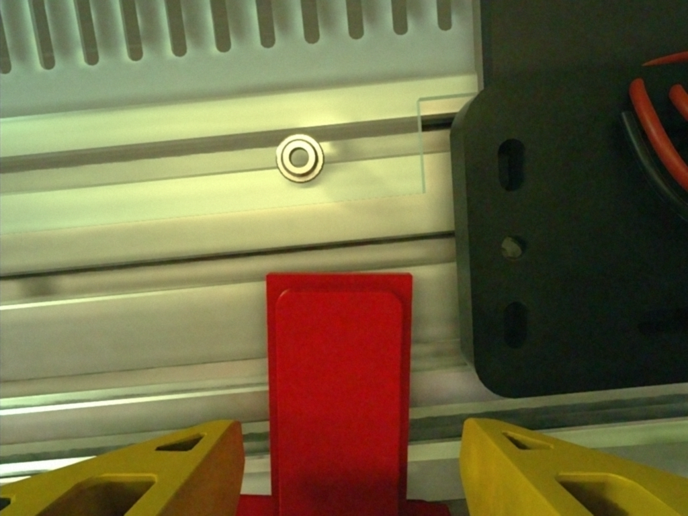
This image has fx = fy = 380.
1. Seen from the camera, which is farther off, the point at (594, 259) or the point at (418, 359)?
the point at (418, 359)
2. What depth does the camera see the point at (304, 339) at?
8.0 centimeters
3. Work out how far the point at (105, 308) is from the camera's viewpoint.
10.4 centimeters
